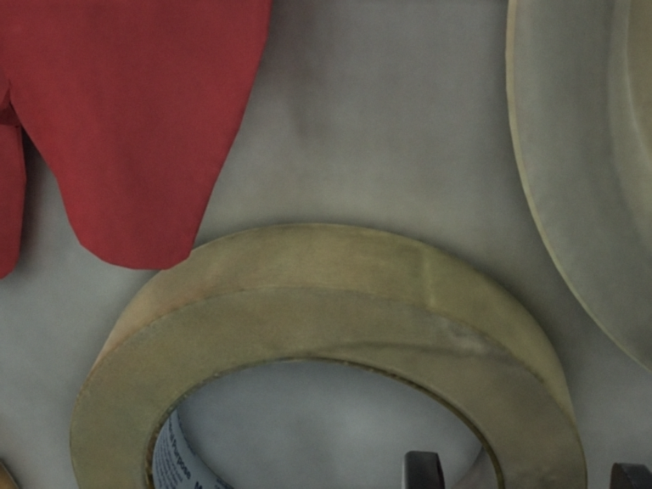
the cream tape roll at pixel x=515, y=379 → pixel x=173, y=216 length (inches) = 3.0
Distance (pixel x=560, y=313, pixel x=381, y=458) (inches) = 2.5
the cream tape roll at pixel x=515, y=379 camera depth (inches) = 5.9
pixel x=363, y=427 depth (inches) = 7.6
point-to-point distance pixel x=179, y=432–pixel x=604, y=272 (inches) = 4.7
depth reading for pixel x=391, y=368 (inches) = 6.0
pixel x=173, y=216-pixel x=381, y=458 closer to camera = pixel x=173, y=216
